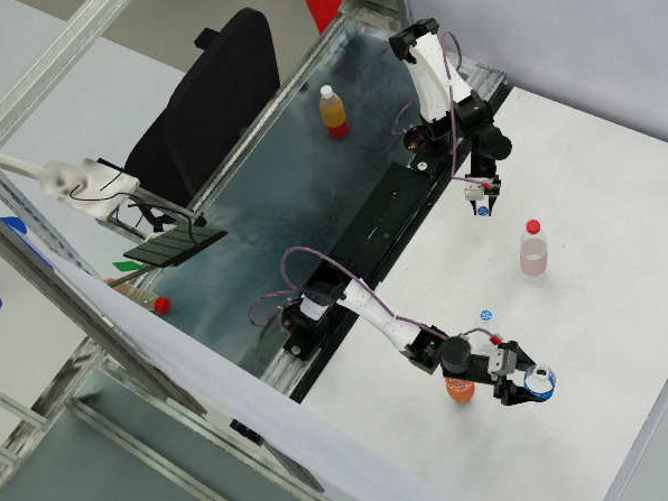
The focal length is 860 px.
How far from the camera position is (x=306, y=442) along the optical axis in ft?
5.239

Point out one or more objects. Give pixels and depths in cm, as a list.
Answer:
- clear bottle (545, 384): 170.1 cm

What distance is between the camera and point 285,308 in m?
2.232

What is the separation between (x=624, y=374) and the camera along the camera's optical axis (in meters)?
1.986

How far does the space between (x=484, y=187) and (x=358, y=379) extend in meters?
0.558

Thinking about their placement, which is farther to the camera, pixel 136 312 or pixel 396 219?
pixel 396 219

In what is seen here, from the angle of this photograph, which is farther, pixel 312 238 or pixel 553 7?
pixel 312 238

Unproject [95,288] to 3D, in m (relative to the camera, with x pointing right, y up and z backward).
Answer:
(-0.426, -0.068, -1.538)

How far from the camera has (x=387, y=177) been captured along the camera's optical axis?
2355 mm

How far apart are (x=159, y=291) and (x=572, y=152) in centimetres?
116.3

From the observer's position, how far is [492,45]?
2.390m

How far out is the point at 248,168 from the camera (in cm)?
246.1

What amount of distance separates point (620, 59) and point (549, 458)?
3.250ft

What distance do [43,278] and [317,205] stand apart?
916 millimetres

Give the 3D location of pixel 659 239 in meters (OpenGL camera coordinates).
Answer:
(0.802, 0.028, -2.130)

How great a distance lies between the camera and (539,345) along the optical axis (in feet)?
6.749

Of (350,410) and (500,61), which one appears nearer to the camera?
(350,410)

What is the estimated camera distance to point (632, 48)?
2090mm
